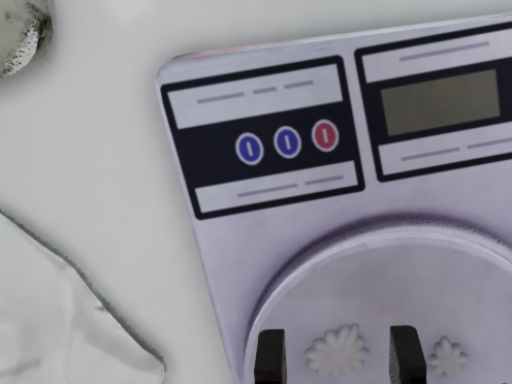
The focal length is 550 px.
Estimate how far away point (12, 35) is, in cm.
20.7
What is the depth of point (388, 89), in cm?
21.6
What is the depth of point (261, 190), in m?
0.23
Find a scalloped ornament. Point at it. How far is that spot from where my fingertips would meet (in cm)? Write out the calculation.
Where the fingertips would meet: pixel (338, 358), depth: about 16.8 cm
Scalloped ornament: pixel (332, 357), depth: about 23.0 cm
Ahead = object depth - fingertip depth = 23.0 - 16.8 = 6.2 cm
Right of the fingertips: about 0.0 cm
Down from the fingertips: about 2.5 cm
Total distance = sqrt(ahead^2 + right^2 + down^2) = sqrt(6.2^2 + 0.0^2 + 2.5^2) = 6.7 cm
